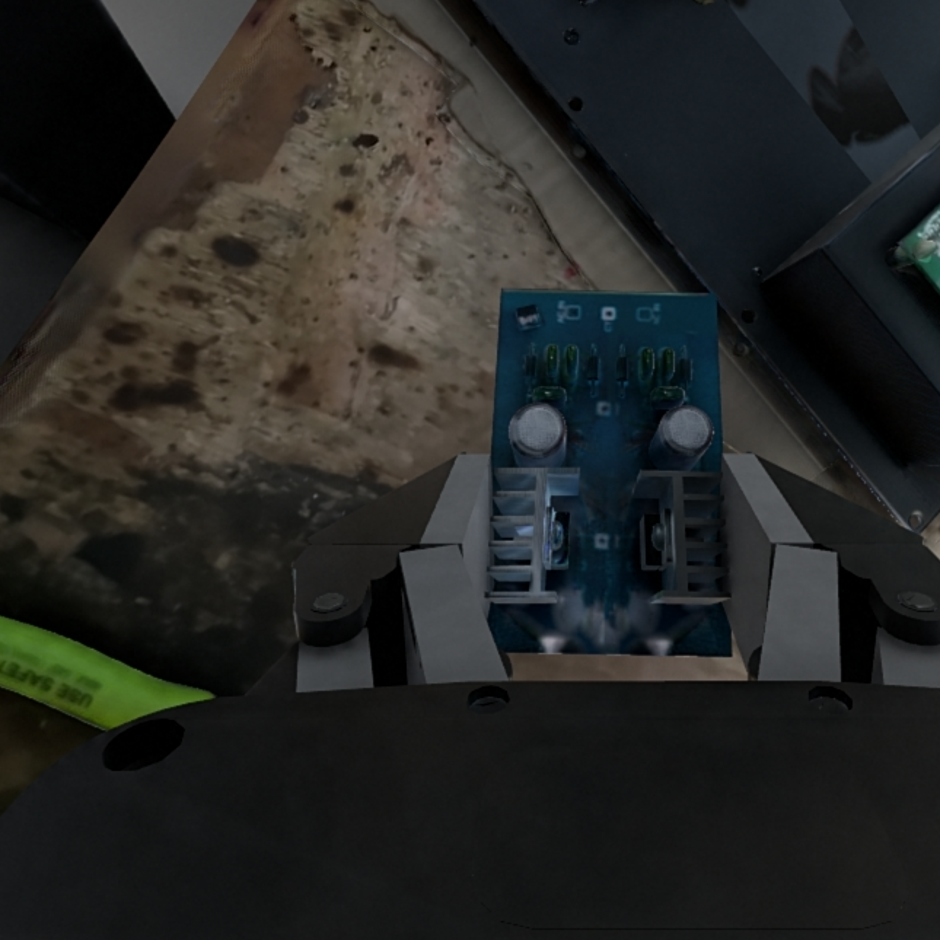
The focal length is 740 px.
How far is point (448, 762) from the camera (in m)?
0.047
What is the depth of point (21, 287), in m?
0.700
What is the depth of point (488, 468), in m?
0.137
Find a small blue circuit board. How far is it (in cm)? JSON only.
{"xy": [595, 378], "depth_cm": 16.6}
